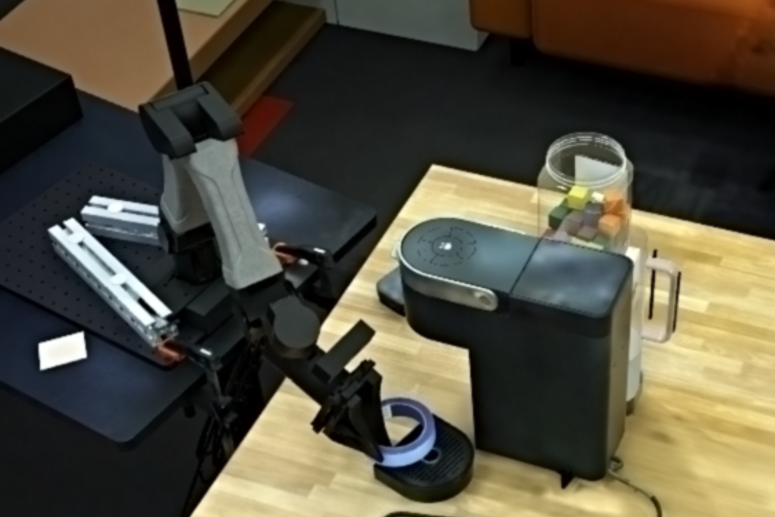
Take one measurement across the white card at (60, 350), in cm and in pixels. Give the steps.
Physical span ≈ 6.6 cm
Opposite edges: (40, 356), (85, 344)
Span in pixels = √((85 - 40)² + (356 - 344)²) = 47 px
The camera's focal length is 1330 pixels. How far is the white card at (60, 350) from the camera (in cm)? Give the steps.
Distance = focal length · physical span / span in pixels = 1330 · 6.6 / 47 = 186.8 cm
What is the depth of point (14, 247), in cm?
210.4
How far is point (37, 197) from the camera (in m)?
2.192
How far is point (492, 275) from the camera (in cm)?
162.1
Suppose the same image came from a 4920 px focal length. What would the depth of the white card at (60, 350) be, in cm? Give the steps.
Distance = focal length · physical span / span in pixels = 4920 · 6.6 / 47 = 690.9 cm
